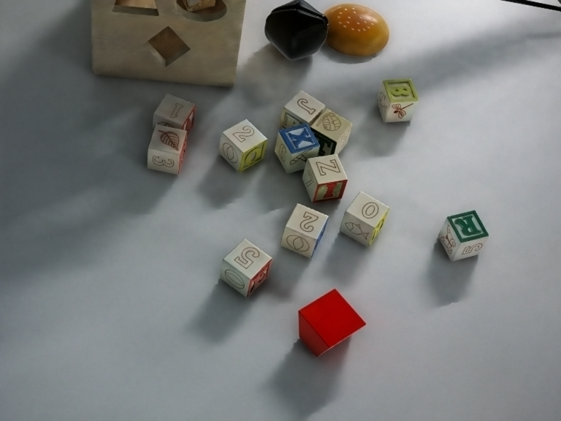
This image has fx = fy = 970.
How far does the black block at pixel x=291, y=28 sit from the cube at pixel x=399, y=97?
Roughly 5.0 inches
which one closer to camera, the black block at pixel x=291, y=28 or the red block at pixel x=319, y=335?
The red block
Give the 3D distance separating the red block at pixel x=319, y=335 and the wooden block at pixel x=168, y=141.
Roughly 9.1 inches
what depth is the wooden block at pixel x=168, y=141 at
Roughly 34.4 inches
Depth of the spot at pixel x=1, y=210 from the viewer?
Roughly 33.1 inches
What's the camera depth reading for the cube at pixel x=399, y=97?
Roughly 37.2 inches
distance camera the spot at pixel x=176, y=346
Roughly 31.0 inches
